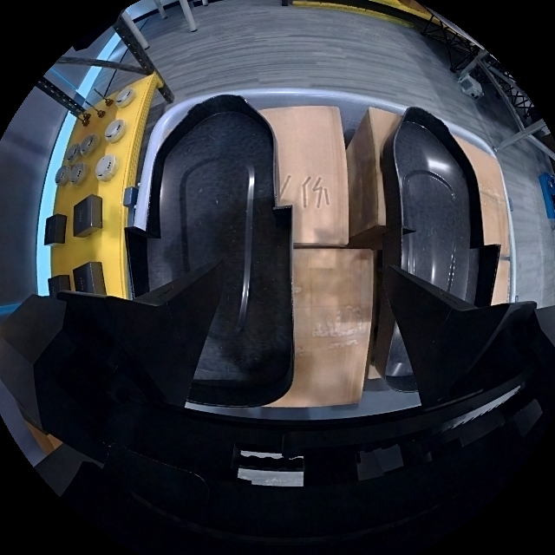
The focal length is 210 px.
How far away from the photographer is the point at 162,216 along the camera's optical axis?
0.615 ft

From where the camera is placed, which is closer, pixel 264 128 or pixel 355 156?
pixel 264 128

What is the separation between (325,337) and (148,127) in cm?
115.5

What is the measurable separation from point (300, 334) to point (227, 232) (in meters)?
0.116

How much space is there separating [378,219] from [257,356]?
0.580 feet

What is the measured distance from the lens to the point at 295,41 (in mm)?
671

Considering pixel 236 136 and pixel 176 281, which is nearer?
pixel 176 281

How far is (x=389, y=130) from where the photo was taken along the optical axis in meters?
0.181

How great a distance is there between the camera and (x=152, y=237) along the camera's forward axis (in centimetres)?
17.9

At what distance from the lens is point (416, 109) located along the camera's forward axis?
0.159 m

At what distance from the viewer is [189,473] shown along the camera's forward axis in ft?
0.040

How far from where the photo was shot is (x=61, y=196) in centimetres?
51.6

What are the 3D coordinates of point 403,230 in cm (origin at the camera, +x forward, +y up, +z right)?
(14.5, 3.7, 10.0)

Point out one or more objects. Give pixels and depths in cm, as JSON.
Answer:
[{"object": "black box", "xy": [86, 209], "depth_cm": 45.4}]

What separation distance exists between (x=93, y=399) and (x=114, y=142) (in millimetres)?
866

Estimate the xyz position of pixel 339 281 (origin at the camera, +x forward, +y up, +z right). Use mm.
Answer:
(189, -4, 57)

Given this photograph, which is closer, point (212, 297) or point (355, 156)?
point (212, 297)

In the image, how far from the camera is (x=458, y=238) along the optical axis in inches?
7.11
